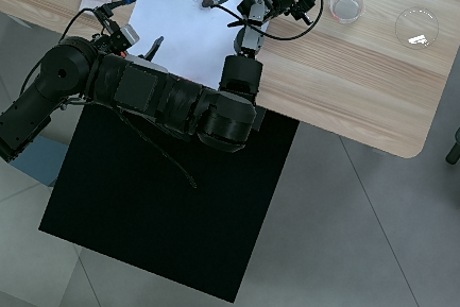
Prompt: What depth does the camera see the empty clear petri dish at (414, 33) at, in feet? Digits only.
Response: 10

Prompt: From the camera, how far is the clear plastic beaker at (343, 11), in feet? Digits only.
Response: 10

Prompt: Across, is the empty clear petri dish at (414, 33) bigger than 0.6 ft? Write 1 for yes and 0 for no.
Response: 0

